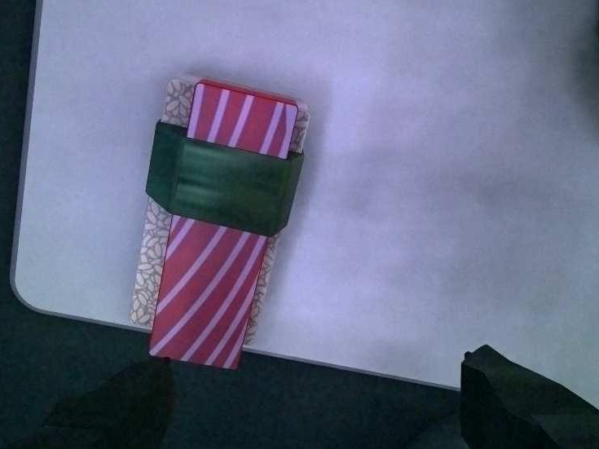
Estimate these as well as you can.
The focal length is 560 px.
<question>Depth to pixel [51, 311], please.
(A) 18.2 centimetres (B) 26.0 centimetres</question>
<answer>(A)</answer>
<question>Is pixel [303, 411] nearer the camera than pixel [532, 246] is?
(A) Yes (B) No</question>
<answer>(B)</answer>
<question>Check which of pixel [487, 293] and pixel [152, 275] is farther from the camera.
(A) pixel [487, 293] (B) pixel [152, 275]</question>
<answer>(A)</answer>
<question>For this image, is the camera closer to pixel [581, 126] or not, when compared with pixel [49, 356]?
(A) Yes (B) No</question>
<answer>(A)</answer>
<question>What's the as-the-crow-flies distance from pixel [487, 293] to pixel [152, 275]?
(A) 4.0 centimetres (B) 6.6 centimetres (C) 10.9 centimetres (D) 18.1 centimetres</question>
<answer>(C)</answer>
